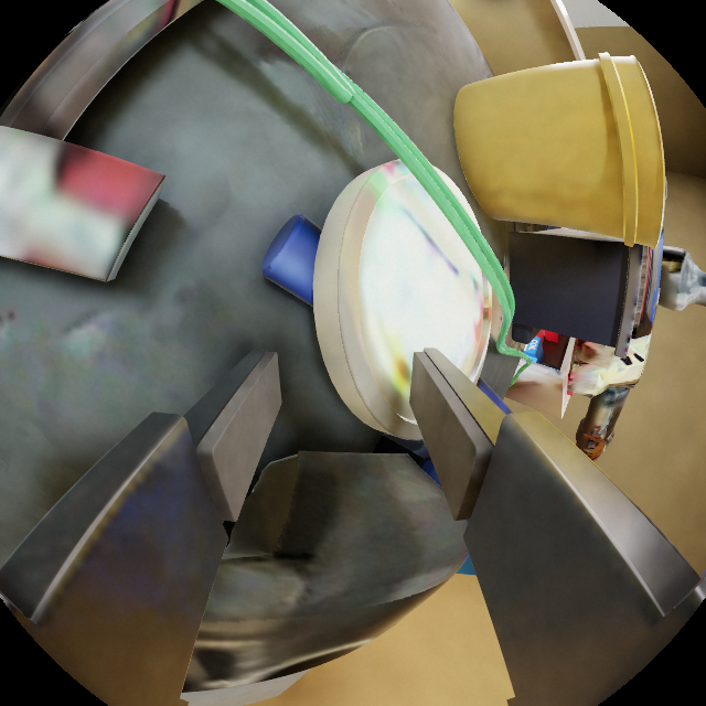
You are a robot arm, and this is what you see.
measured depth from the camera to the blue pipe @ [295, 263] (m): 0.076
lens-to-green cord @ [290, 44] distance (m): 0.042
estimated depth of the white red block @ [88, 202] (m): 0.034
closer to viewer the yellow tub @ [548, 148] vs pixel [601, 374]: yellow tub @ [548, 148]
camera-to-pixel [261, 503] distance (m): 0.088
